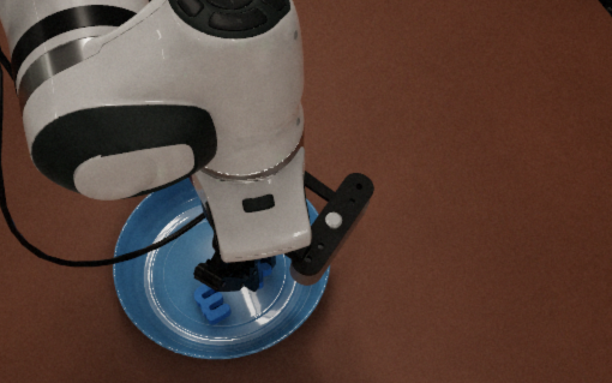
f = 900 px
Along the camera's viewing axis, the spot at pixel 429,287 is 84.2 cm out.
The distance between the lens and the blue letter near 219,298 is 81.7 cm.
The spot at pixel 283,192 sits 61.3 cm from the camera.
In this image, the depth of the spot at pixel 241,322 is roughly 82.0 cm.
The spot at pixel 25,100 lies at roughly 53.9 cm from the camera.
Seen from the camera, of the spot at pixel 384,167 and the spot at pixel 147,100 the further one is the spot at pixel 384,167.
The scene depth at the spot at pixel 444,166 is 91.5 cm.
